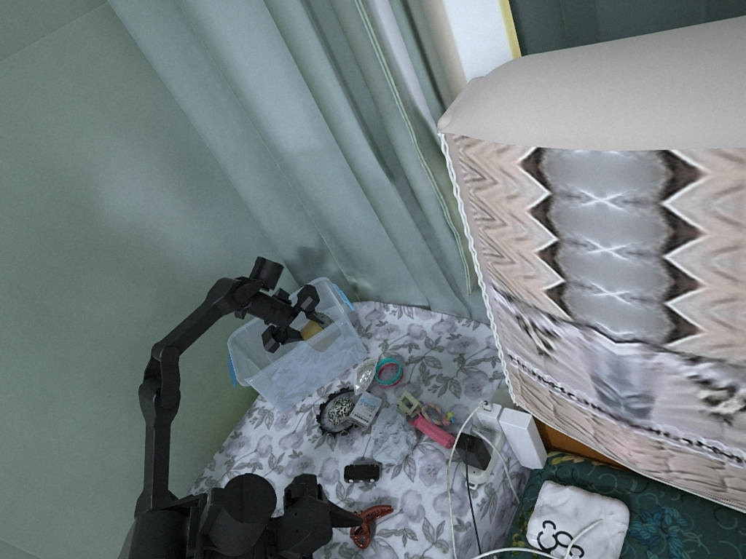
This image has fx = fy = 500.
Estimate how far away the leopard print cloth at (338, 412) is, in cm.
114.5
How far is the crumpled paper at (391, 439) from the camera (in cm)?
100.0
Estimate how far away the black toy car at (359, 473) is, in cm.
100.0
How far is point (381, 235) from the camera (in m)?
1.170
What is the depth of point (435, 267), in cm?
109.8
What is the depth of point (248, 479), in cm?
53.2
